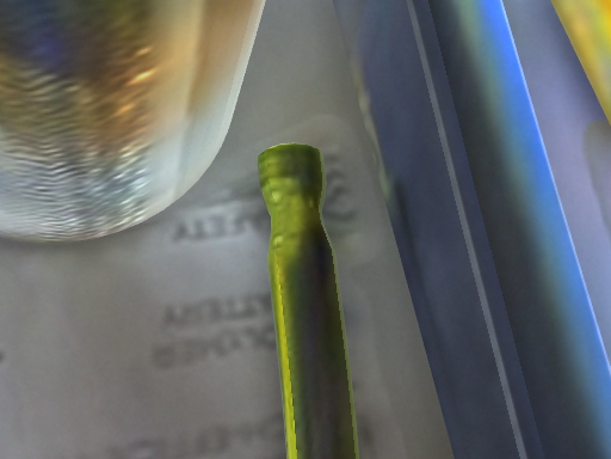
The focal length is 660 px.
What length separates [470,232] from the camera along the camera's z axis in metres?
0.070

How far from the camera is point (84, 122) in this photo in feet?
0.280

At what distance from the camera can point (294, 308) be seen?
0.114 m

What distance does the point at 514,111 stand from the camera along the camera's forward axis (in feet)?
0.229

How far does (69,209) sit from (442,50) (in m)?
0.068

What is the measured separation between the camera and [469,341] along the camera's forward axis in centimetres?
9.7

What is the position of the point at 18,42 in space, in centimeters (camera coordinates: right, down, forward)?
(-3.0, -1.9, 6.8)

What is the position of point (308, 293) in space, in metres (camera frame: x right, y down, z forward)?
(0.001, 0.011, 0.114)

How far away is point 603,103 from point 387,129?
0.041 meters

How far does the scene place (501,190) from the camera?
6.6 centimetres

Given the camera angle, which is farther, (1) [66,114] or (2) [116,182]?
(2) [116,182]

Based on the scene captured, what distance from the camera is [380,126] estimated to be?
0.127 meters

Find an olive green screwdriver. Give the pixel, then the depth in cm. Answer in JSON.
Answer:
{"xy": [315, 392], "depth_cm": 10.9}

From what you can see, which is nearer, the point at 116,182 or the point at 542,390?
the point at 542,390

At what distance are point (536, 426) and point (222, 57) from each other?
62 mm

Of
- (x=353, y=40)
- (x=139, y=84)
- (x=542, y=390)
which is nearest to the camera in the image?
(x=542, y=390)

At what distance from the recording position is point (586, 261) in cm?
11.9

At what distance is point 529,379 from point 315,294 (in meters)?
0.056
